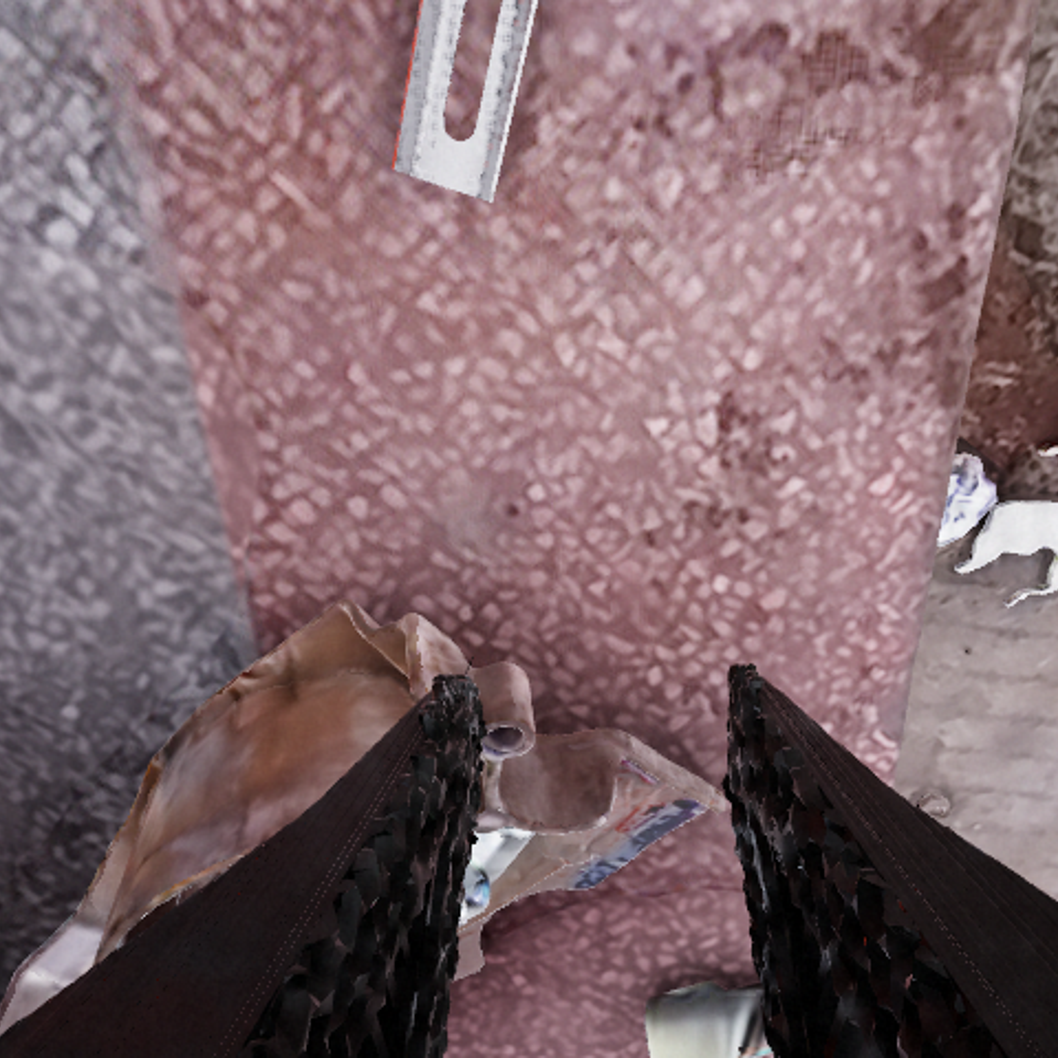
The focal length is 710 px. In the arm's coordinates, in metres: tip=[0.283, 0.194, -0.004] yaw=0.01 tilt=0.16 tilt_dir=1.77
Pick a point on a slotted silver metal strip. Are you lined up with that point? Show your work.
Slotted silver metal strip: pixel (426, 95)
Where the gripper would land: (606, 505)
Error right in the image ≈ -0.037 m
Error up in the image ≈ 0.090 m
Image right, in the arm's axes = (cos(yaw), sin(yaw)) = (cos(0.01), sin(0.01)) = (1.000, 0.010)
Image up, in the arm's axes = (-sin(yaw), cos(yaw)) = (-0.010, 1.000)
Move = error right · image right + error up · image up = -0.037 · (1.000, 0.010) + 0.090 · (-0.010, 1.000) = (-0.038, 0.090) m
New position = tip + move = (0.283, 0.194) + (-0.038, 0.090) = (0.245, 0.284) m
Distance to move = √((-0.038)² + 0.090²) = 0.098 m
Lined up (within 0.02 m)? 0.098 ≥ 0.02, so no
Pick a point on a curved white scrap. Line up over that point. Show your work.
Curved white scrap: pixel (1048, 519)
Where the gripper would land: (606, 505)
Error right in the image ≈ 0.224 m
Error up in the image ≈ -0.069 m
Image right, in the arm's axes = (cos(yaw), sin(yaw)) = (cos(0.01), sin(0.01)) = (1.000, 0.010)
Image up, in the arm's axes = (-sin(yaw), cos(yaw)) = (-0.010, 1.000)
Move = error right · image right + error up · image up = 0.224 · (1.000, 0.010) + (-0.069) · (-0.010, 1.000) = (0.225, -0.067) m
New position = tip + move = (0.283, 0.194) + (0.225, -0.067) = (0.508, 0.127) m
Distance to move = √(0.225² + (-0.067)²) = 0.235 m
Lined up already (within 0.02 m)? 0.235 ≥ 0.02, so no
